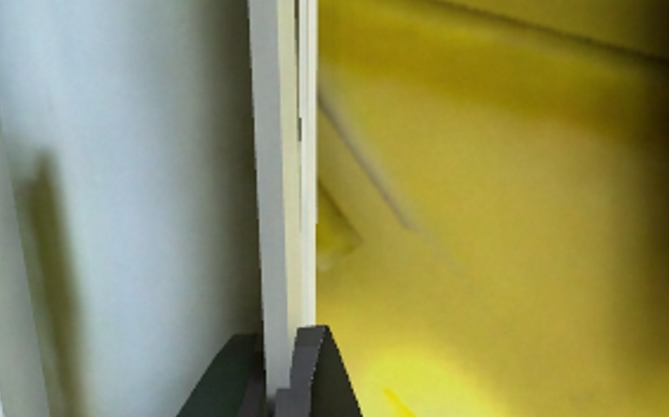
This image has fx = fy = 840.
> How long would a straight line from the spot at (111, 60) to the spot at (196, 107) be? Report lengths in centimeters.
The direct distance between the spot at (111, 60) and the spot at (196, 107) works out to 1.0 centimetres.
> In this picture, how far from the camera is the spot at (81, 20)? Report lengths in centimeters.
The depth of the spot at (81, 20) is 9.3 centimetres.
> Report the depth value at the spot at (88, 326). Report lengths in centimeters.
In this image, the depth of the spot at (88, 326) is roughly 10.6 centimetres.
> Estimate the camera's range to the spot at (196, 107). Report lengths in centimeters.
Measured from the camera, the spot at (196, 107) is 9.6 centimetres away.
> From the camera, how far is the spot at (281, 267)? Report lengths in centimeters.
By my estimate, the spot at (281, 267) is 7.8 centimetres from the camera.
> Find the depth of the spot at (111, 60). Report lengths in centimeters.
The photo places the spot at (111, 60) at a depth of 9.4 centimetres.
